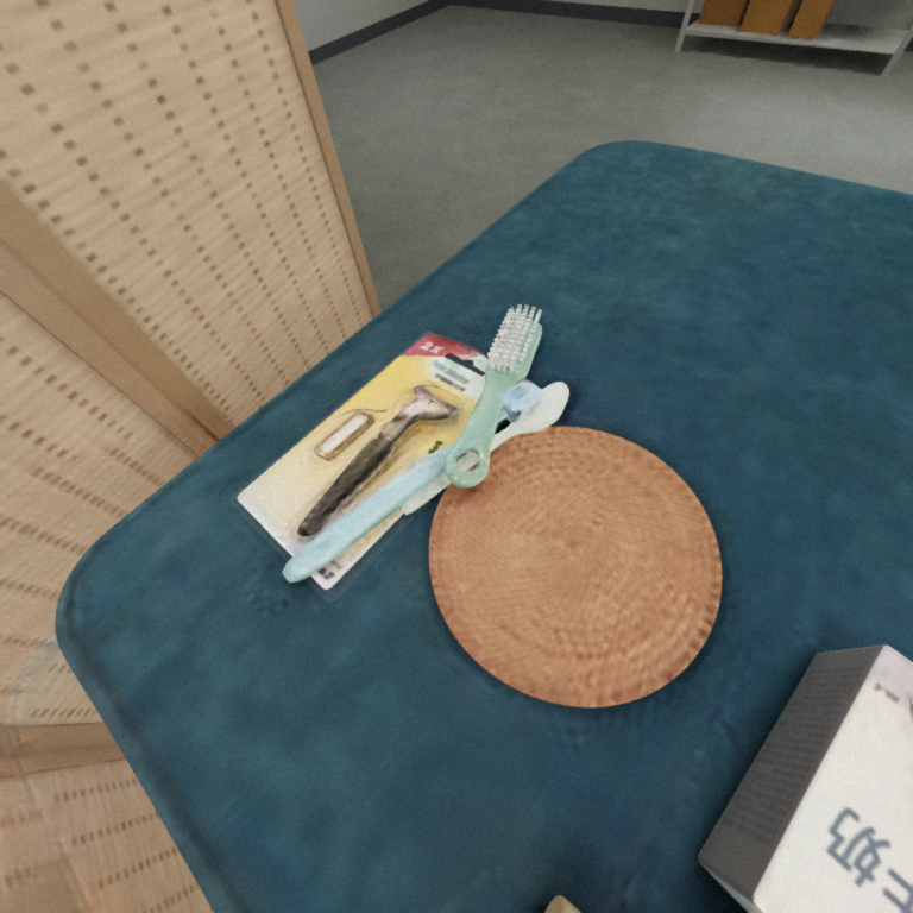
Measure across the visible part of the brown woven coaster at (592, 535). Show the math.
True span ≈ 15.7 cm
Edges: (468, 654), (687, 484)
Span in pixels = √((687 - 468)² + (654 - 484)²) = 277 px
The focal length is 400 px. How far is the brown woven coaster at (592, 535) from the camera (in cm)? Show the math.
Distance = focal length · true span / span in pixels = 400 · 15.7 / 277 = 22.7 cm
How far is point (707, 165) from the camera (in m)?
0.430
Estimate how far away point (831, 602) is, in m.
0.201
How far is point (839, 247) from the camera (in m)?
0.343
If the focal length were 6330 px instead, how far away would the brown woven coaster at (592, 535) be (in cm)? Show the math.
Distance = focal length · true span / span in pixels = 6330 · 15.7 / 277 = 358.8 cm
